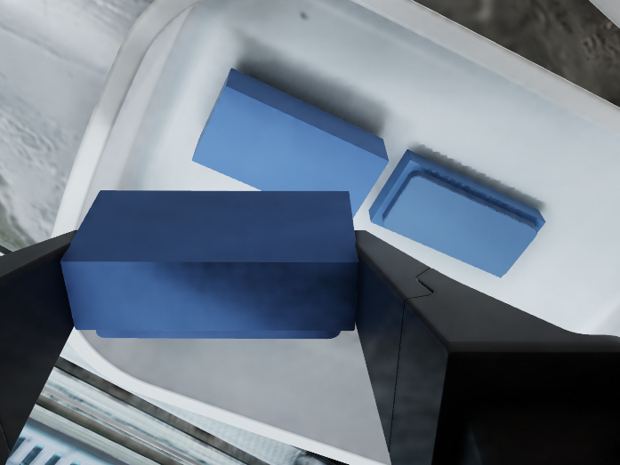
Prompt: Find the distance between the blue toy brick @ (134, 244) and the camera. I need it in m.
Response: 0.143 m.

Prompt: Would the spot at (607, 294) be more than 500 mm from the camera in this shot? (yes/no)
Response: No.

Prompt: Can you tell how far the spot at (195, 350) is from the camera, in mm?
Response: 254 mm.

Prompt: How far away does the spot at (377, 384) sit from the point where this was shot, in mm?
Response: 131 mm.

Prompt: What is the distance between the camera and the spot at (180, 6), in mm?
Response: 161 mm.

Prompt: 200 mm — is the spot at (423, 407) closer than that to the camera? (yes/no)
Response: Yes.

